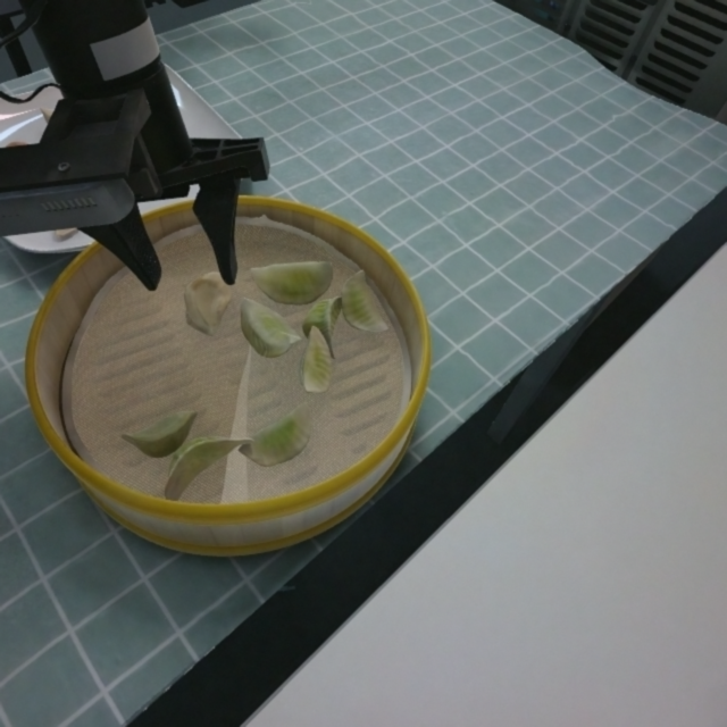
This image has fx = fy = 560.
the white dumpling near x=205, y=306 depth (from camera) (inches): 16.0
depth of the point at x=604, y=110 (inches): 26.6
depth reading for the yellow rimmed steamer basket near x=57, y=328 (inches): 14.9
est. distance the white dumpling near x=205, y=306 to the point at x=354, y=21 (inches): 21.3
